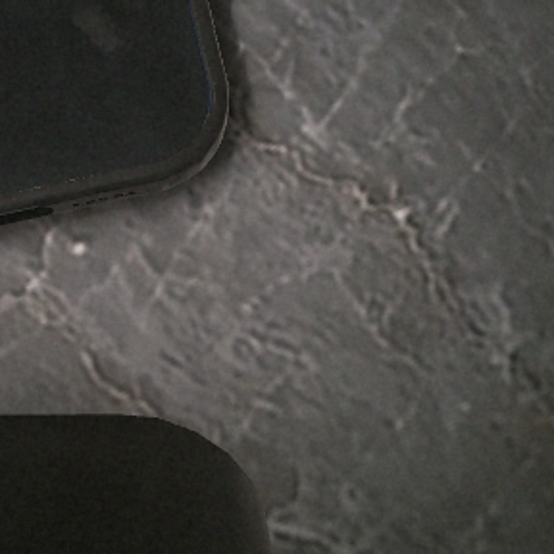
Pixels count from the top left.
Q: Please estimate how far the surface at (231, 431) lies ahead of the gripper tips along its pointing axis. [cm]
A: 3.3
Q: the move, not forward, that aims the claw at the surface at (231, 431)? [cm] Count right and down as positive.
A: 1.2, 2.9
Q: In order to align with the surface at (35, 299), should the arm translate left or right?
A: left
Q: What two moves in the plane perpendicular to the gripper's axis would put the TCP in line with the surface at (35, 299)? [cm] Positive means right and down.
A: -1.9, 1.2
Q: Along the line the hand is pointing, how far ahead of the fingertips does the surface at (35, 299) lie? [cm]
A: 4.6
